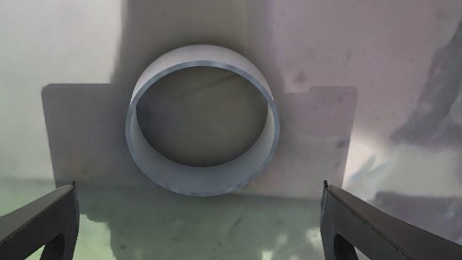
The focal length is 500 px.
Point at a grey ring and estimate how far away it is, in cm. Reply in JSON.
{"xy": [237, 174], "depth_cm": 21.1}
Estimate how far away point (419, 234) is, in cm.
11.5
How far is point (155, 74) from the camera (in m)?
0.183
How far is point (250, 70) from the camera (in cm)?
18.9
